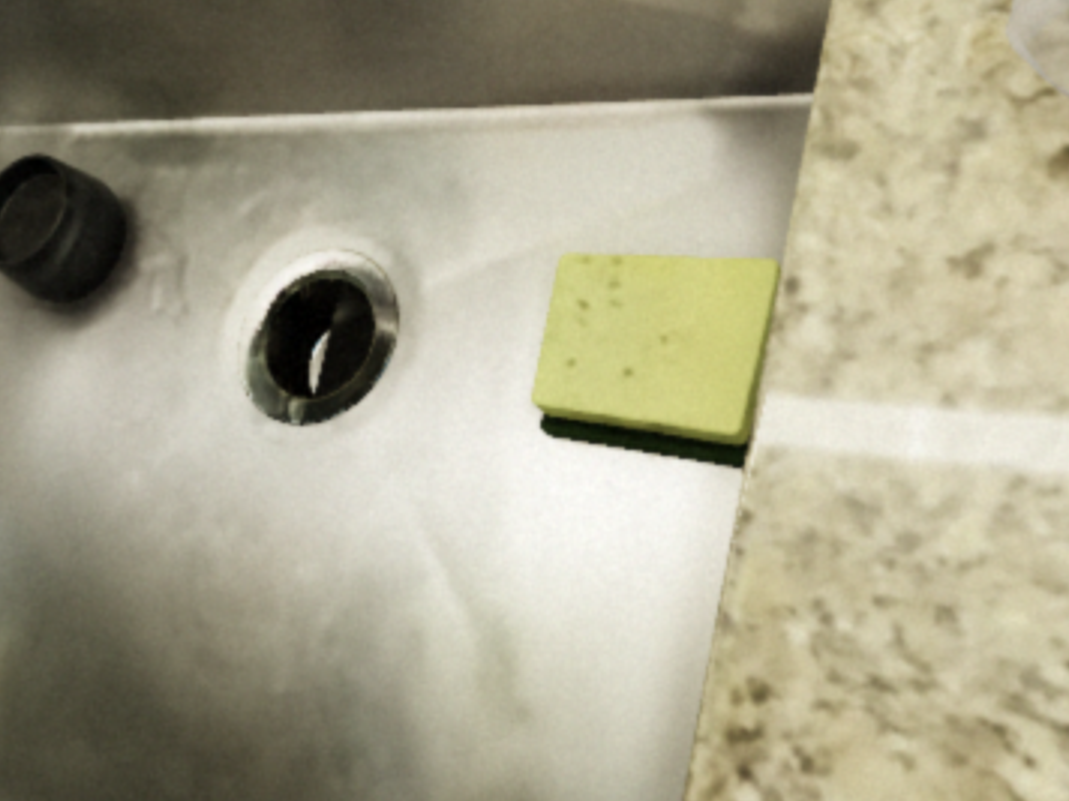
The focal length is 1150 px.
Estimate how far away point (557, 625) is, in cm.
45.0
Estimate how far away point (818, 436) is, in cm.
28.3
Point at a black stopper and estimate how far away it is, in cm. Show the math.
Pixel: (16, 217)
Edges: (8, 278), (93, 177)
Size in pixels = sqrt((93 - 8)^2 + (278 - 177)^2) = 132 px
Actual size: about 6.8 cm
Distance = focal length * actual size / size in pixels = 1150 * 6.8 / 132 = 59.2 cm
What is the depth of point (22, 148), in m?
0.660
